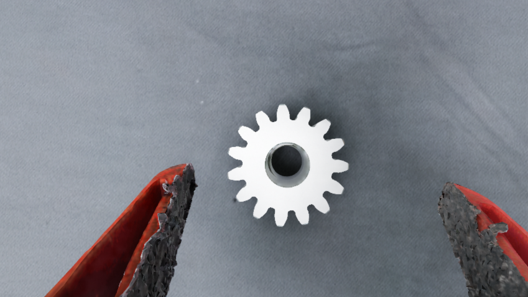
Is the spot at (417, 93) less than 0.06 m from where the fingers end? Reply YES or NO.
NO
Please tell me how far I should go up or down in the gripper's frame to center on the planetary gear at pixel (280, 129).
up by 0.008 m
Estimate how far the planetary gear at pixel (280, 129) sits to the left or right of the gripper tips.
left by 0.012 m
The planetary gear at pixel (280, 129): still ahead of the fingertips after they advance 0.059 m in the direction they face? Reply YES or NO.
NO
